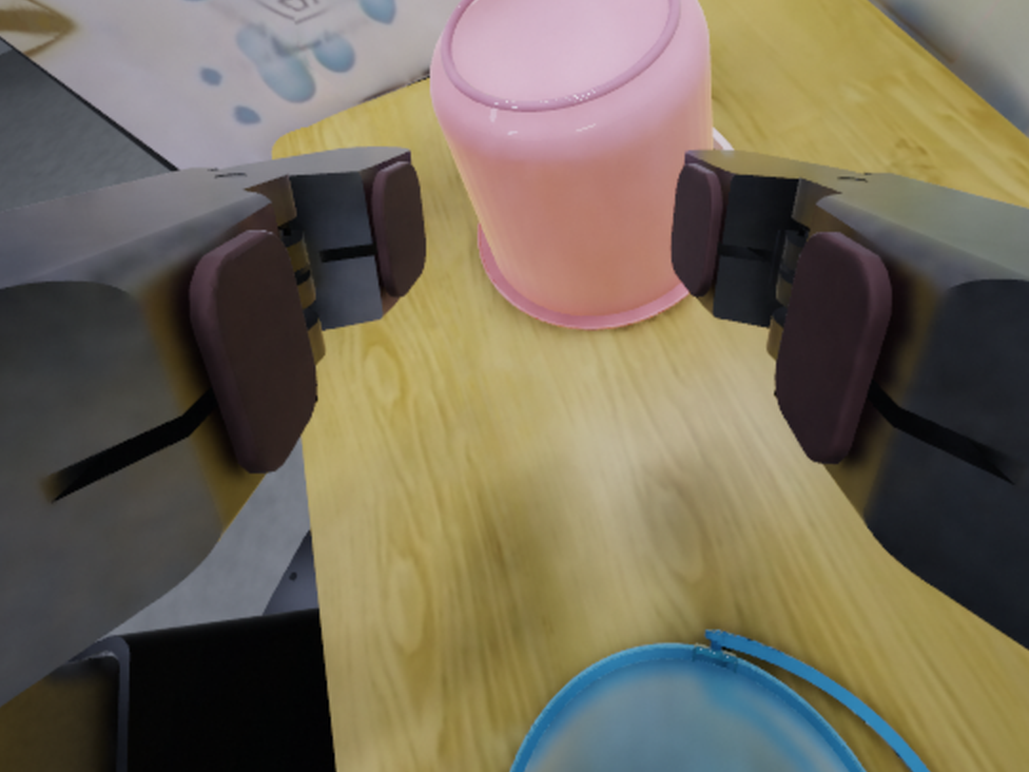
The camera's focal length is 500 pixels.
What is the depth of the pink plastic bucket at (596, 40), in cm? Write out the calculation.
Real size ≈ 14.8 cm
Edge pixels: (462, 176), (711, 98)
Size in the image = √((711 − 462)² + (176 − 98)²) = 261 px
Distance = focal length × real size ÷ size in the image = 500 × 14.8 ÷ 261 = 28.4 cm
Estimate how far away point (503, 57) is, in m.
0.27
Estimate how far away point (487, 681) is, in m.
0.30
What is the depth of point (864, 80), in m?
0.44
